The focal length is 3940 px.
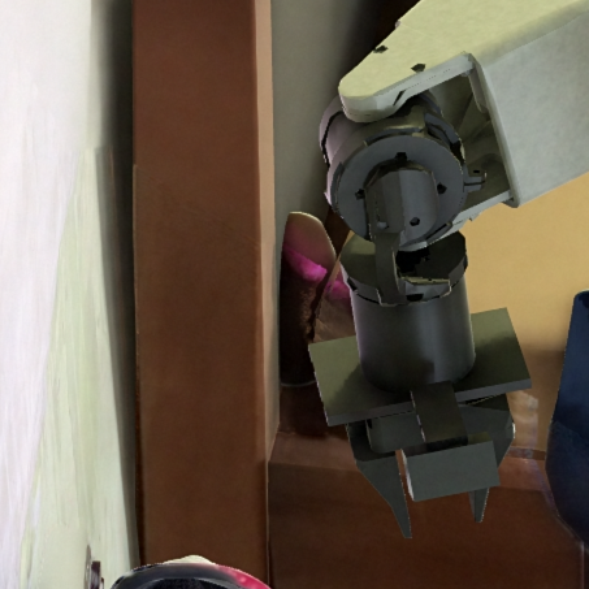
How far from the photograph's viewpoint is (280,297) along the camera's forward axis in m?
2.83

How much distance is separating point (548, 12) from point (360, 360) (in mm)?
204

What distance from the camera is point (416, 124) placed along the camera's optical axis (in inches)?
72.98

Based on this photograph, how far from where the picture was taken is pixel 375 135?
184.9 centimetres

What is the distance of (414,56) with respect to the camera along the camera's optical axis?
1.87m

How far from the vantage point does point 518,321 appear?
2741 millimetres

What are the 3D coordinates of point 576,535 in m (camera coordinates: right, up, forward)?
(0.202, -0.172, 2.810)

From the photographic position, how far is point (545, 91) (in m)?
1.88

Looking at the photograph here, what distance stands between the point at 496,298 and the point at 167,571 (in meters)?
0.58

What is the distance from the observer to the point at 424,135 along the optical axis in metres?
1.85

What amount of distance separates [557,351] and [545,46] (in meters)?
0.88

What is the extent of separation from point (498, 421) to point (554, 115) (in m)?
0.16

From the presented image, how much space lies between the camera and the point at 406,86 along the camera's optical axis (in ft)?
6.09

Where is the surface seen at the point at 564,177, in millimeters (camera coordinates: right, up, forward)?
(131, 57, 1906)

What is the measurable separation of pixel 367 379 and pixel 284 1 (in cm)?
77.0

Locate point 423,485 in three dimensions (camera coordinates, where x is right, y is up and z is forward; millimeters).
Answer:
(61, -91, 1871)

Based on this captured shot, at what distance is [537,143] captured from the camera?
74.43 inches
